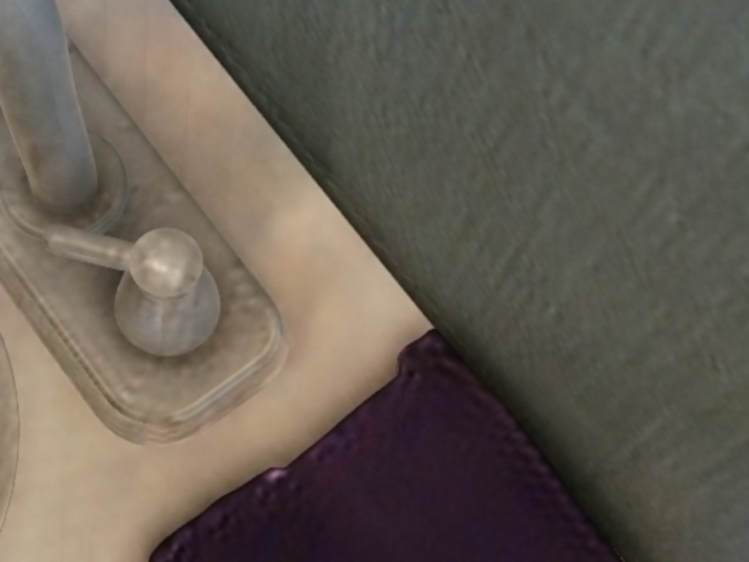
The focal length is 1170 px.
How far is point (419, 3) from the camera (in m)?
0.26
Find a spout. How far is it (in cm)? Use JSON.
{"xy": [32, 69], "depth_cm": 25.5}
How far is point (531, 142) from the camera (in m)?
0.26
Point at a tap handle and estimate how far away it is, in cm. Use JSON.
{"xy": [159, 308], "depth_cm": 30.6}
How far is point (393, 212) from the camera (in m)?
0.34
